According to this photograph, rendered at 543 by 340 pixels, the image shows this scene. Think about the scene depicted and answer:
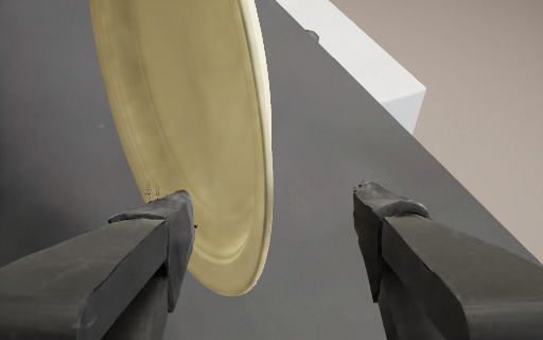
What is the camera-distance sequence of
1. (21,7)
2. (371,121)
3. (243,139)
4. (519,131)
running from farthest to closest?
(519,131) → (21,7) → (371,121) → (243,139)

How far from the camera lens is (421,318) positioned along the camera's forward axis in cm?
13.8

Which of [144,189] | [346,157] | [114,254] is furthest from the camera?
[346,157]

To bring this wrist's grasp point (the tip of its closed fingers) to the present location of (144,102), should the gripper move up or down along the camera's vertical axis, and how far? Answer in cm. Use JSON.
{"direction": "up", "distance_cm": 3.9}

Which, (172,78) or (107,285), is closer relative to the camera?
(107,285)

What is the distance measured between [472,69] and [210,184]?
1.716 m

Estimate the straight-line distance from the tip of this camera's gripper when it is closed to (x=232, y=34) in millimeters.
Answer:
59

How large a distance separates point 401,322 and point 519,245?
0.837 feet

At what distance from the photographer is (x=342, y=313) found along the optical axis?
32.2cm

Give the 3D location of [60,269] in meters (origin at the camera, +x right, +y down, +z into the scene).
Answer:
(-0.035, 0.017, 0.108)

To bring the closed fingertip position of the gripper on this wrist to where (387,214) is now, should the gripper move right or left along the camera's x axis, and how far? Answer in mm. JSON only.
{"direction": "right", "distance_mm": 25}

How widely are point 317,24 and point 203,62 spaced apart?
35.75 inches

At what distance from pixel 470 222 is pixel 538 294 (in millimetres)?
289

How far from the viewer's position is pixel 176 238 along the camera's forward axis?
14.5 cm

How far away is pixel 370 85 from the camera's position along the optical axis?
988mm

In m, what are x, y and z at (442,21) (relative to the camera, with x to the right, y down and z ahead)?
(0.538, -0.465, 2.017)

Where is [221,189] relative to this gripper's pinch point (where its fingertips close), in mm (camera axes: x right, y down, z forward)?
(-19, 0, 75)

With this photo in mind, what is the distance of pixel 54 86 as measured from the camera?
43.5 centimetres

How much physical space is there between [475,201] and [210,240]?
0.199 metres

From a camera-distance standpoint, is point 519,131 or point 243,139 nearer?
point 243,139

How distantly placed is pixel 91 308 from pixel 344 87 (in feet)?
1.246

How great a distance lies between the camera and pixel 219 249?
0.245 meters

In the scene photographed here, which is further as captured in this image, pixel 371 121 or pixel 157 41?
pixel 371 121

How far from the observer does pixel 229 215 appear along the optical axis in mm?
242

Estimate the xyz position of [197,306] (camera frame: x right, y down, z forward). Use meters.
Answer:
(-0.037, 0.068, 0.319)

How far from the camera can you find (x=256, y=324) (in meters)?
0.314

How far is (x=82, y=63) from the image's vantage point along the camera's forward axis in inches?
17.98
